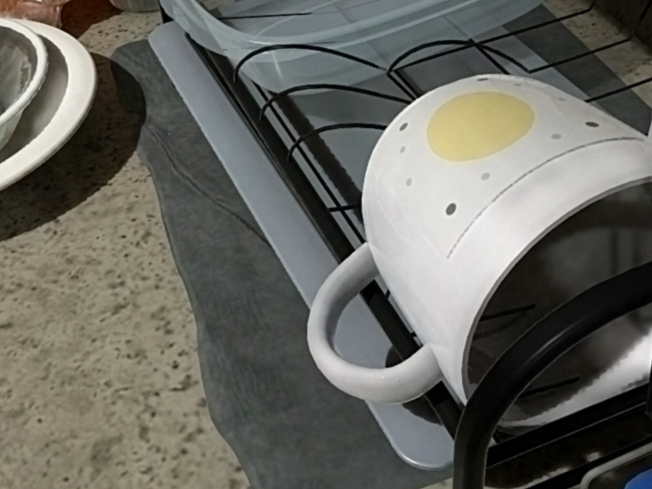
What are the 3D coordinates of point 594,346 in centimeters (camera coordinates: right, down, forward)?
(10.0, 3.8, 31.7)

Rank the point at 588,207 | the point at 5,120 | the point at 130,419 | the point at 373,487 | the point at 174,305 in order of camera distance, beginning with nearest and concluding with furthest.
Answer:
the point at 588,207 < the point at 373,487 < the point at 130,419 < the point at 174,305 < the point at 5,120

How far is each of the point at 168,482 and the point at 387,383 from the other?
0.482 ft

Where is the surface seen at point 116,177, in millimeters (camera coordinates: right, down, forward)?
(-132, -42, 534)

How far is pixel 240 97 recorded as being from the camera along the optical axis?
43.1cm

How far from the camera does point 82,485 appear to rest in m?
0.37

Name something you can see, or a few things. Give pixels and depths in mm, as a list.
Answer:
- fluted white dish [16, 70]: 570 mm

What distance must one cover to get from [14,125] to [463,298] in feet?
1.25

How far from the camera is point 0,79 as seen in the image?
58.4 cm

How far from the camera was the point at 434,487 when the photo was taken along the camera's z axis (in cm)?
35.8

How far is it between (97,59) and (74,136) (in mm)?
97

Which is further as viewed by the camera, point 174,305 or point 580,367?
point 174,305

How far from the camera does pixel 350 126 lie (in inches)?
14.04

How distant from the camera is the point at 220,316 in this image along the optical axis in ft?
1.44

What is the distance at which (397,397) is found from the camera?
0.28 m

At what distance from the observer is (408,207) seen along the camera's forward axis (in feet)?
0.90

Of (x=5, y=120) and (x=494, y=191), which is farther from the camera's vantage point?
(x=5, y=120)

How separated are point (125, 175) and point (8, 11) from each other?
0.21 metres
